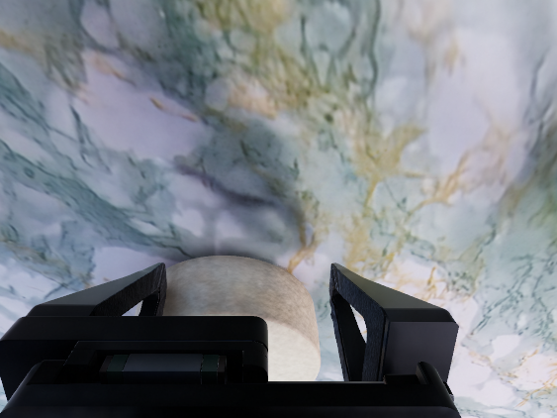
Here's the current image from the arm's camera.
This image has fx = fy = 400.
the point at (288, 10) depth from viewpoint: 0.13 metres.
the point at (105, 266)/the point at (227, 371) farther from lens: The point at (105, 266).
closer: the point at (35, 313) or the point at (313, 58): The point at (35, 313).
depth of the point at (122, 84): 0.14 metres.
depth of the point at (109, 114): 0.15 metres.
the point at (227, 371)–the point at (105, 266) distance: 0.13 metres.
